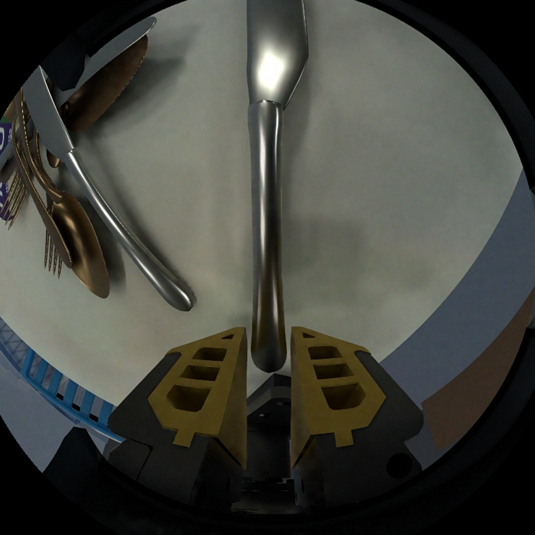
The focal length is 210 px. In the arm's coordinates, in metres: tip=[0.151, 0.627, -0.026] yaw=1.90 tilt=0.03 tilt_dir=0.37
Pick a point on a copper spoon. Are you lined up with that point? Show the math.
Copper spoon: pixel (79, 226)
Where the gripper would land: (269, 296)
Error right in the image: about -0.118 m
Error up in the image: about 0.051 m
Image right, in the arm's axes = (cos(yaw), sin(yaw)) = (cos(1.90), sin(1.90)) = (-0.323, 0.946)
Image up, in the arm's axes = (-sin(yaw), cos(yaw)) = (-0.946, -0.323)
Move = error right * image right + error up * image up = -0.118 * (-0.323, 0.946) + 0.051 * (-0.946, -0.323) = (-0.010, -0.128) m
Target = tip + move = (0.151, 0.627) + (-0.010, -0.128) = (0.141, 0.499) m
Length of the move = sqrt((-0.010)^2 + (-0.128)^2) = 0.128 m
Lined up (within 0.02 m)? 0.128 >= 0.02, so no
